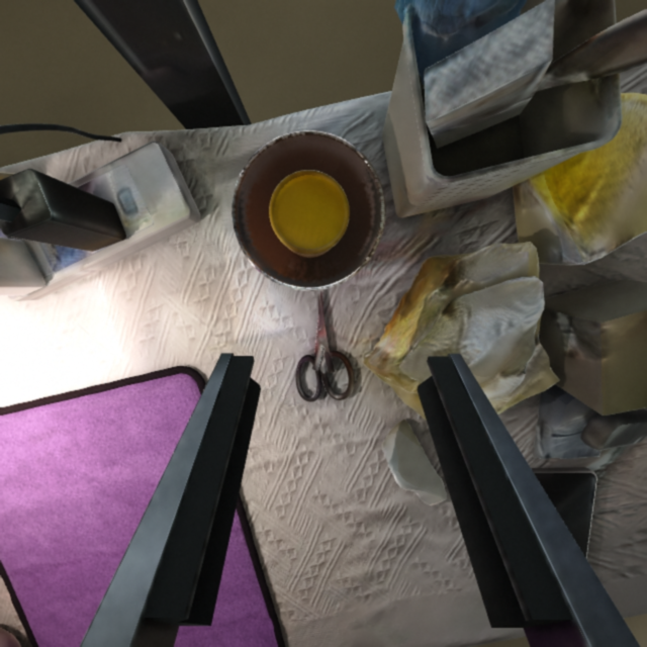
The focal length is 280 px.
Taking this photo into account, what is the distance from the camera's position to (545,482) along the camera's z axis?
29.3cm

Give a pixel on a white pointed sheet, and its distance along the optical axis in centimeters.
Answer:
(412, 459), 27.6 centimeters

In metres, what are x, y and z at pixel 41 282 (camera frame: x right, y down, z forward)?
(-0.256, -0.037, 0.254)

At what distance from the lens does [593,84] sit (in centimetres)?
15.3

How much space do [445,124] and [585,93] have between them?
0.091m

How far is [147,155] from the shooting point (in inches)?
9.60

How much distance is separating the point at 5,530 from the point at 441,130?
56.1cm

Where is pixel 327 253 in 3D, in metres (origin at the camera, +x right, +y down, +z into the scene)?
(0.003, -0.066, 0.262)

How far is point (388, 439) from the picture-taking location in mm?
275

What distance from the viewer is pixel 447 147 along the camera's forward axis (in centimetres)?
20.5

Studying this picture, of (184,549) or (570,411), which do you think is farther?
(570,411)

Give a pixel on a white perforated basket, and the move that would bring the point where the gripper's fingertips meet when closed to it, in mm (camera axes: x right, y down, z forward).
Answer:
[554, 112], offset (141, -150, 63)

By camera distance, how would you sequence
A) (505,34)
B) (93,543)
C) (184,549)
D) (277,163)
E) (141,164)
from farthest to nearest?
(93,543), (141,164), (277,163), (505,34), (184,549)

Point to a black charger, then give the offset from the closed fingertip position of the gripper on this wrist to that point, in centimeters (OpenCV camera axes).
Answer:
[68, 220], offset (-18.5, -8.7, 8.0)

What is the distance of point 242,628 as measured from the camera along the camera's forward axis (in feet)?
1.085

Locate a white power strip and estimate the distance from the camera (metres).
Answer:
(143, 197), 0.249 metres

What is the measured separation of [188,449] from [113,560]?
0.398 metres

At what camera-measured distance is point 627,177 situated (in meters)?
0.210

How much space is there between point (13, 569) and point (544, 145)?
0.659 metres

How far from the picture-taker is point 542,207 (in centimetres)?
21.7

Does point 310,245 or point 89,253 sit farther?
point 89,253
